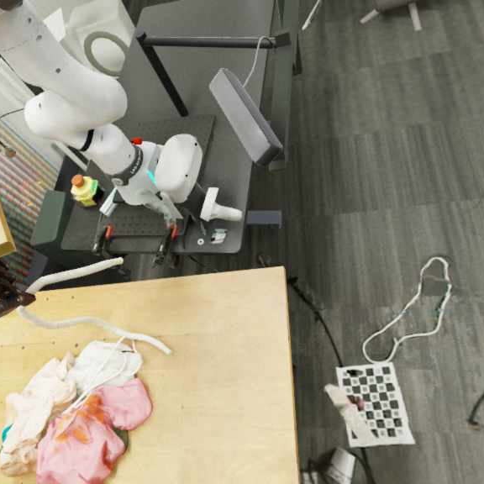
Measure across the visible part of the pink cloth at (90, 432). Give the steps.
Physical size ≈ 14.3 cm
Endpoints: (63, 414), (122, 454)
Size in the image = √((122 − 63)² + (454 − 414)²) = 71 px
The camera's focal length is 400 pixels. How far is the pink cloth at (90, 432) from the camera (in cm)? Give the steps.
Depth = focal length × physical size ÷ size in the image = 400 × 14.3 ÷ 71 = 80.6 cm
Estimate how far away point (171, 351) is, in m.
0.88
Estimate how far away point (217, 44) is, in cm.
102.9
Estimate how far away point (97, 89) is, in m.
0.89
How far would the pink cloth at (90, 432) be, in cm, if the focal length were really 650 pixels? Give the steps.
Depth = focal length × physical size ÷ size in the image = 650 × 14.3 ÷ 71 = 130.9 cm
